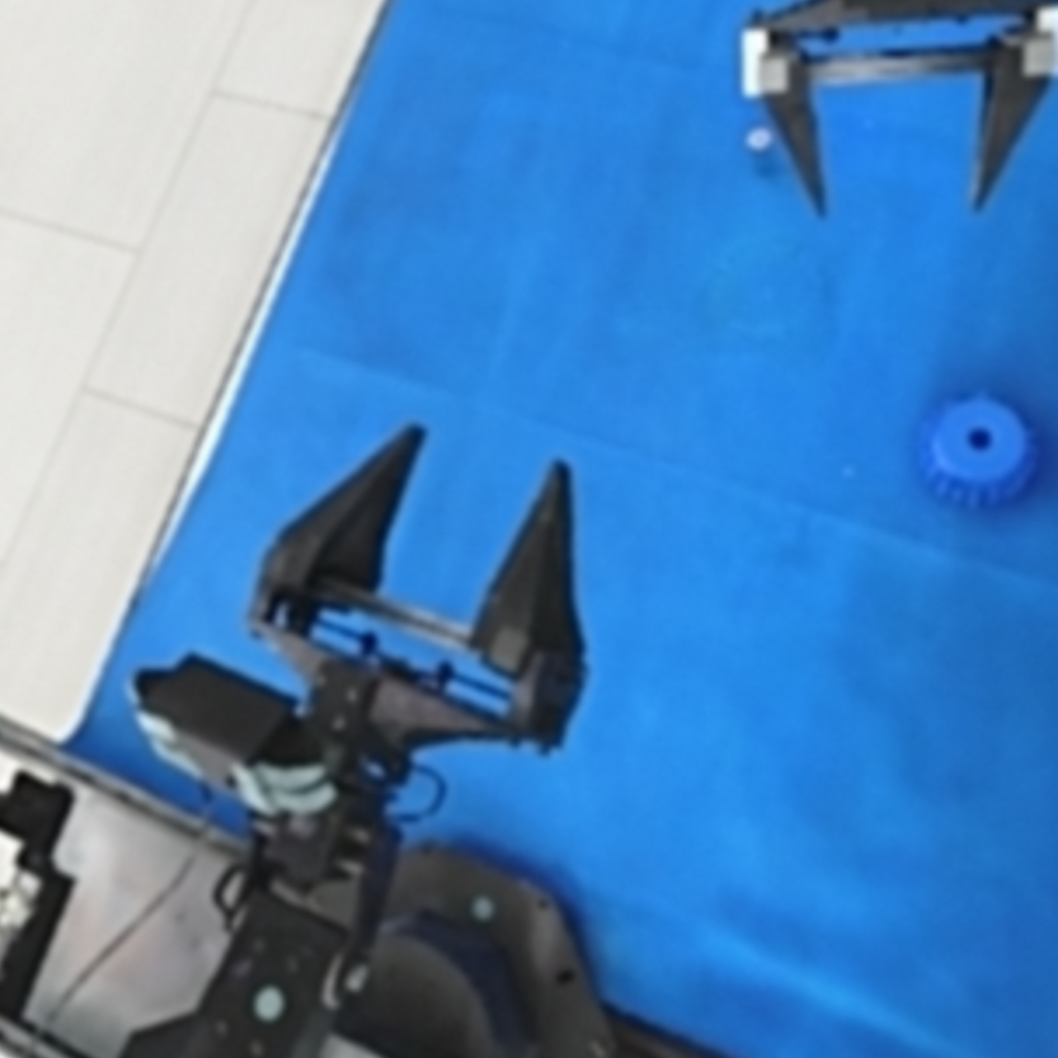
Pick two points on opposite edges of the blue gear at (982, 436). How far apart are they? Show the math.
Real size ≈ 6.5 cm
Edges: (953, 495), (1001, 399)
Apparent size = √((1001 − 953)² + (495 − 399)²) = 107 px
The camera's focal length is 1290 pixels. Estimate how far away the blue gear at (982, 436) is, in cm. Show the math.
Depth = focal length × real size / apparent size = 1290 × 6.5 / 107 = 78.4 cm
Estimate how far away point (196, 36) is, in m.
2.052
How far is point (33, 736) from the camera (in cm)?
92.2
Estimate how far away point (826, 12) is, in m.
0.640
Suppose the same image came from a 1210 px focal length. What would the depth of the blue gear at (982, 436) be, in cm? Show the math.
Depth = focal length × real size / apparent size = 1210 × 6.5 / 107 = 73.5 cm
